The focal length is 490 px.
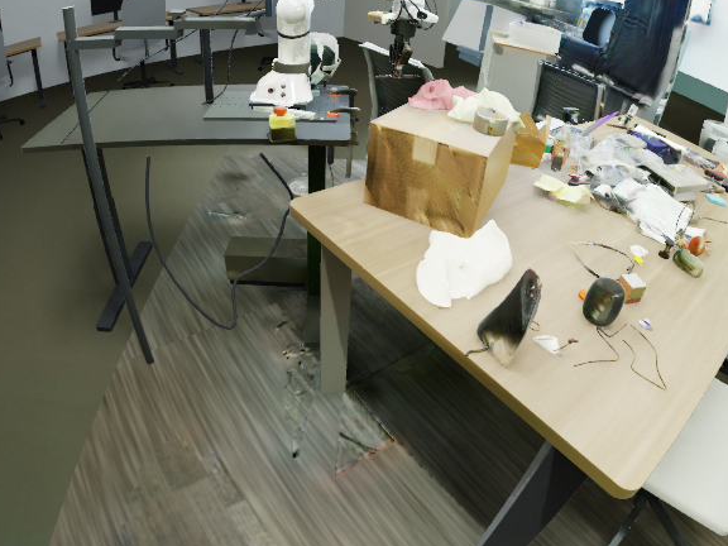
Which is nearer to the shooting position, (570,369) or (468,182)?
(570,369)

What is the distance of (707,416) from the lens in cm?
112.8

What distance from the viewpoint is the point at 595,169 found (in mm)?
1676

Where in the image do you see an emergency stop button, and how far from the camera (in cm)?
(285, 128), 140.4 cm

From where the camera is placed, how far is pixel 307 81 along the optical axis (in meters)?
1.58

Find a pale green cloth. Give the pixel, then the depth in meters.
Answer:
(461, 109), 1.338 meters

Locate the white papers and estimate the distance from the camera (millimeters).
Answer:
[664, 214], 1537 millimeters

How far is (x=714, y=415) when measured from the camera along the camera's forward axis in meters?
1.13

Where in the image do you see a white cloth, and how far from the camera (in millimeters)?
(489, 249), 1236 millimeters

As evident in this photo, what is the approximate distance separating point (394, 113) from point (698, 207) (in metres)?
1.35

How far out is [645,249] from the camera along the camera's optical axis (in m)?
1.37

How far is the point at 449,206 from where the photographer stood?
4.303 ft

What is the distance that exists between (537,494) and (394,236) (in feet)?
2.51

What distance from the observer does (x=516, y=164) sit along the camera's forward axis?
5.876 feet

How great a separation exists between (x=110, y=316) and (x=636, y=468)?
204.0cm

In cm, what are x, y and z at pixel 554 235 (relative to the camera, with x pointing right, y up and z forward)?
(57.9, 11.3, 139.6)

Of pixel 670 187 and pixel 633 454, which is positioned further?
pixel 670 187

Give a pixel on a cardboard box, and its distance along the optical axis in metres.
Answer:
(410, 171), 1.323 metres

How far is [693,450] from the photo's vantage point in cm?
103.9

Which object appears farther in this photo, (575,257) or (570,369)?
(575,257)

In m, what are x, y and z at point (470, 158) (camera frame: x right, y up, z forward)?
(0.275, 0.294, 1.204)

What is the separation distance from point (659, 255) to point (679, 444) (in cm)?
60.4
